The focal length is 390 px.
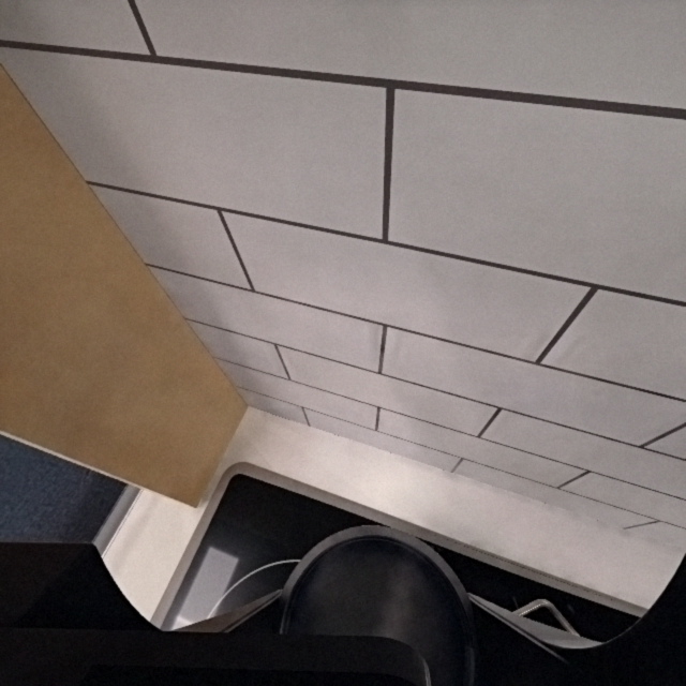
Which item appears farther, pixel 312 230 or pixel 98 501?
pixel 98 501

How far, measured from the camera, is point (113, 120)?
0.097 m

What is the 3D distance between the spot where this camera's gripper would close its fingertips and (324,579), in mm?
19

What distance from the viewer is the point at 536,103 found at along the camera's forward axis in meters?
0.063

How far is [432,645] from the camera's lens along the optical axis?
0.126 m

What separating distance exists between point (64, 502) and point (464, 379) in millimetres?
415

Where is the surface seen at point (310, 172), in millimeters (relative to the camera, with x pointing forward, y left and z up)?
(89, 8, 40)

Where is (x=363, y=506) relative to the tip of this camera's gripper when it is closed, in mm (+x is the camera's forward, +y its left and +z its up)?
(98, -3, -7)

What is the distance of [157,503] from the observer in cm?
24.9

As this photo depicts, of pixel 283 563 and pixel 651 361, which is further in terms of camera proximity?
pixel 283 563

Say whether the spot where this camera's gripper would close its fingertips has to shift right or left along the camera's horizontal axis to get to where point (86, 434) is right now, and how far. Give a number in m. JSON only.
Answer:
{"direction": "left", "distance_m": 0.108}

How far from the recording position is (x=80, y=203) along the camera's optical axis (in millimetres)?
121

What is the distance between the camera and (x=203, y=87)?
0.081 meters

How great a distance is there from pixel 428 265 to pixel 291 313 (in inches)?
2.47

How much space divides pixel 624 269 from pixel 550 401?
66mm

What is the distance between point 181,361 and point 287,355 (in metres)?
0.055

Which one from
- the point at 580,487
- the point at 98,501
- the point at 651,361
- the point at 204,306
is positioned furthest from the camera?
the point at 98,501

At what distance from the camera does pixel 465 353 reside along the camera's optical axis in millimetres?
129

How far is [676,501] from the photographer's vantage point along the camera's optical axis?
169 mm

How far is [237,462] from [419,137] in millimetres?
236

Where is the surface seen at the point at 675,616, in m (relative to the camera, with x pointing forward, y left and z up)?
(0.046, -0.040, -0.033)

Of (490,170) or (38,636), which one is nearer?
(38,636)

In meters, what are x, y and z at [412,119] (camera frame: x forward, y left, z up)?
(0.072, -0.013, 0.041)

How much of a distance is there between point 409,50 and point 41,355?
0.435 ft

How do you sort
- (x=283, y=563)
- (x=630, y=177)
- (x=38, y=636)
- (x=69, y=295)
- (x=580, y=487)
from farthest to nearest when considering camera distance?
(x=283, y=563) → (x=580, y=487) → (x=69, y=295) → (x=630, y=177) → (x=38, y=636)

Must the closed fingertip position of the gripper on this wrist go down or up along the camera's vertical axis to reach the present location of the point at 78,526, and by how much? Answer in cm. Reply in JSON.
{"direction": "down", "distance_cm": 9.5}

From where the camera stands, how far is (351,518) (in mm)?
233
